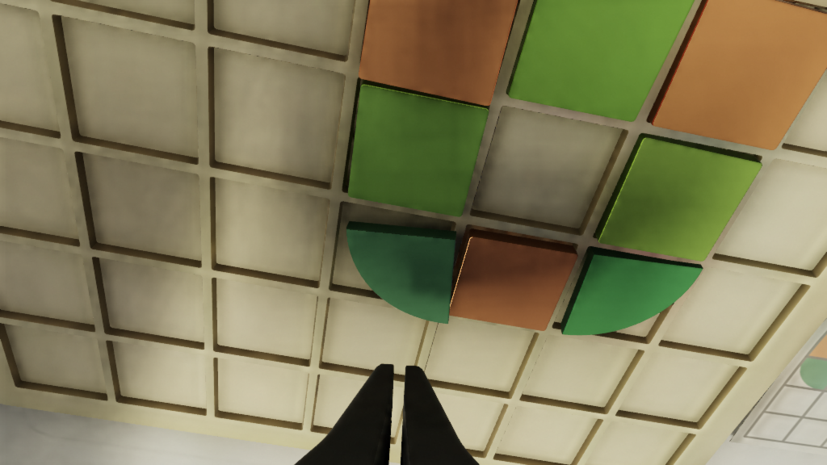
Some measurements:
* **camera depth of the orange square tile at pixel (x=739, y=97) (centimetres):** 10.8
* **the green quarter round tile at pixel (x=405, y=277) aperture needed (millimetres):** 23
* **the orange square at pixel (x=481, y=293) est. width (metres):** 0.026
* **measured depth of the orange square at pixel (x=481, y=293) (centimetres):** 13.9
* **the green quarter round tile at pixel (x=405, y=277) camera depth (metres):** 0.135
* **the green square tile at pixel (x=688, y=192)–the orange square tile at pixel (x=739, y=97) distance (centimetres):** 2.2
